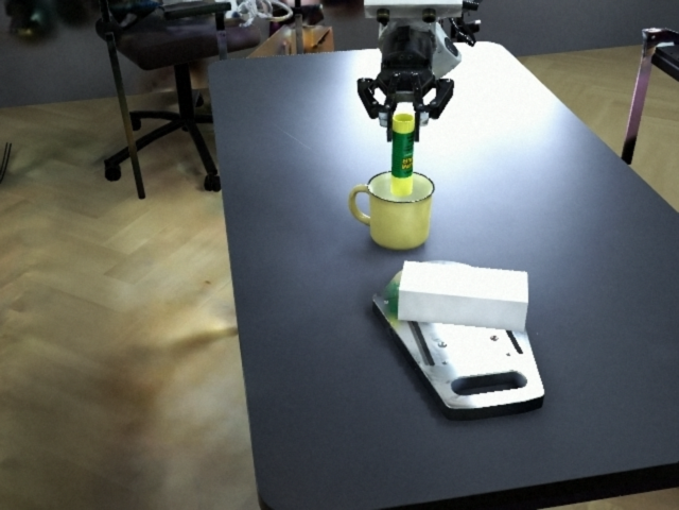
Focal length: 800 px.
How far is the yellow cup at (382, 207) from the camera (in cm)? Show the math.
Physical size ≈ 12.5 cm
Endpoints: (348, 202), (430, 214)
Size in the image = √((430 - 348)² + (214 - 202)²) = 83 px
Depth = focal length · physical size / size in the image = 800 · 12.5 / 83 = 120.5 cm
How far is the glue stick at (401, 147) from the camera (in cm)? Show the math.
Physical size ≈ 8.8 cm
Endpoints: (401, 178), (403, 113)
Size in the image = √((403 - 401)² + (178 - 113)²) = 65 px
Depth = focal length · physical size / size in the image = 800 · 8.8 / 65 = 108.3 cm
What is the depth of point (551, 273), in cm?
110.9
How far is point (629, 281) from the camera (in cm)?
109.2
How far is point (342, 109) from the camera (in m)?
1.59
